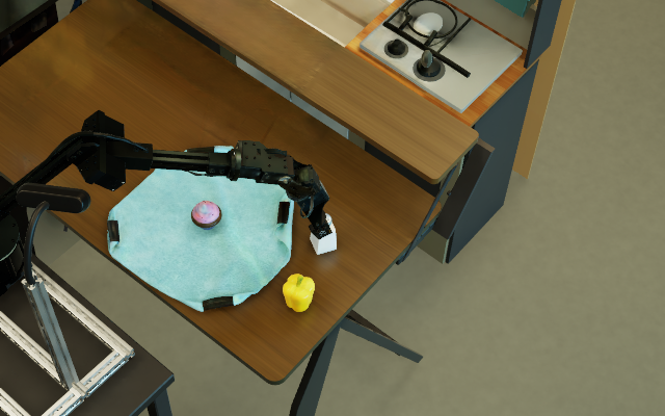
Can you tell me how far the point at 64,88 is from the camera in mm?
2111

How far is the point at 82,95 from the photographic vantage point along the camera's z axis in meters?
2.103

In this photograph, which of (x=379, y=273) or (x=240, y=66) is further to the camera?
(x=240, y=66)

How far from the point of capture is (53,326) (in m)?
1.590

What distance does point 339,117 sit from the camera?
1.923 m

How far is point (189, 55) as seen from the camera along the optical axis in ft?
7.090

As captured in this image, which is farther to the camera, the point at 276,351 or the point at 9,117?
the point at 9,117

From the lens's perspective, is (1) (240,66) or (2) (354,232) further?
(1) (240,66)

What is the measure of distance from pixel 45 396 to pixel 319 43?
745 millimetres

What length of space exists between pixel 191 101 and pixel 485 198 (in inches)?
34.13

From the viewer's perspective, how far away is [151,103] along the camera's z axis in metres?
2.096

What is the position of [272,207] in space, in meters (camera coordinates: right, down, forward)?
(-0.101, -0.001, 1.971)

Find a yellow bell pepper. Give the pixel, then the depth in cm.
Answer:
(294,287), 182.6 cm

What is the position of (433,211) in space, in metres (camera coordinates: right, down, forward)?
(0.171, 0.006, 1.976)

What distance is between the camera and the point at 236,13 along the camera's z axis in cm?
204.9

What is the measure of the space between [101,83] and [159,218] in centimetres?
32.1

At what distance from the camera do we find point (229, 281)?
1888 millimetres

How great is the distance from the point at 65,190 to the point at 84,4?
0.839 m
